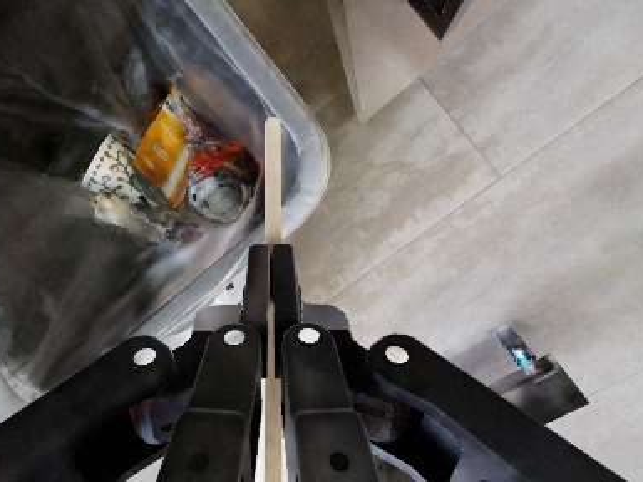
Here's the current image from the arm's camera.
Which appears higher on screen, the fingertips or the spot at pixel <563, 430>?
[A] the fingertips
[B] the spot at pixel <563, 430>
A
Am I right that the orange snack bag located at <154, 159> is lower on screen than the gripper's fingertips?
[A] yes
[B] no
B
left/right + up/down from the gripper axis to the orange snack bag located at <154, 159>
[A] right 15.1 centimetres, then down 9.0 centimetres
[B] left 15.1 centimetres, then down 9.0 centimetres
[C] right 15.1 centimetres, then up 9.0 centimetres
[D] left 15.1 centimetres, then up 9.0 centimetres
B
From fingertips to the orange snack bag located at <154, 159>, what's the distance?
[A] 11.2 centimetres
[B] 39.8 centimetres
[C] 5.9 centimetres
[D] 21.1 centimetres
B
